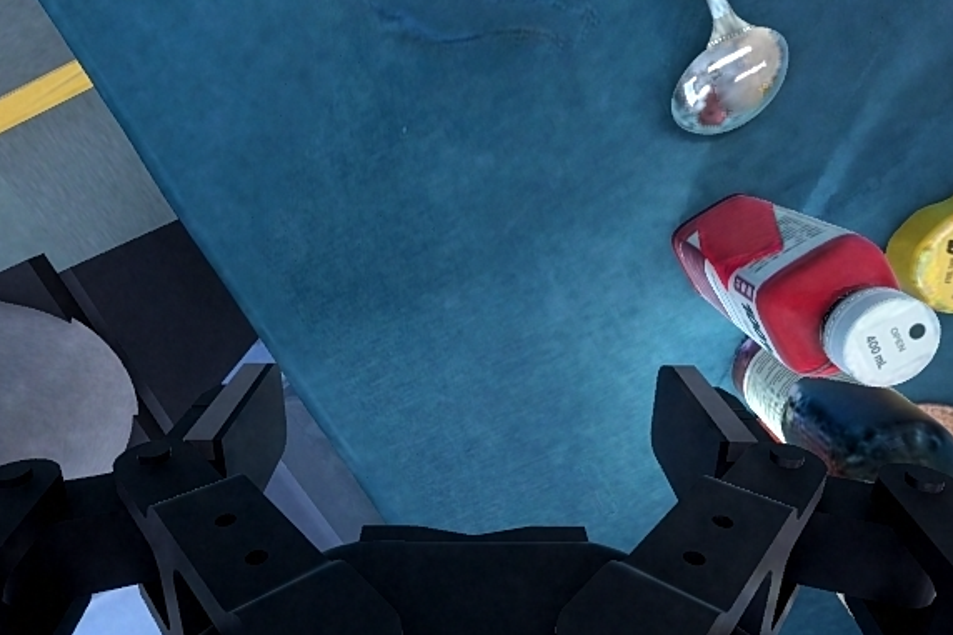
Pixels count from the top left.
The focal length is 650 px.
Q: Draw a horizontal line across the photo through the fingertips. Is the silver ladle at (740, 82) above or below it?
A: above
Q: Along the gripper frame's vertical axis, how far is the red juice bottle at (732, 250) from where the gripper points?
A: down by 1.5cm
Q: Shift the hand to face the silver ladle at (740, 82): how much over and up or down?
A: right by 15.5cm / up by 7.1cm
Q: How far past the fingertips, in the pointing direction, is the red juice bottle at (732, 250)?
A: around 20.9cm
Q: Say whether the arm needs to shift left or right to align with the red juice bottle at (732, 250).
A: right
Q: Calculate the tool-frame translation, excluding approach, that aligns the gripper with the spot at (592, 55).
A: right by 7.8cm / up by 8.6cm
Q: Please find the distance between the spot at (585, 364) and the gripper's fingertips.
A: around 32.9cm
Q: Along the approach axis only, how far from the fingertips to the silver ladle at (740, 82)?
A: around 25.3cm
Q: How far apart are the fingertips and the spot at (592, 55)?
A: around 31.7cm
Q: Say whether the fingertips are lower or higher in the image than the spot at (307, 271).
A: lower
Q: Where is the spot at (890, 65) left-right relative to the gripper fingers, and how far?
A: right by 26.3cm
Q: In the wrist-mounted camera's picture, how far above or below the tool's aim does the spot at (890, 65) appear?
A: up by 8.1cm
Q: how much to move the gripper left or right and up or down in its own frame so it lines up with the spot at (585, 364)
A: right by 8.6cm / down by 11.8cm
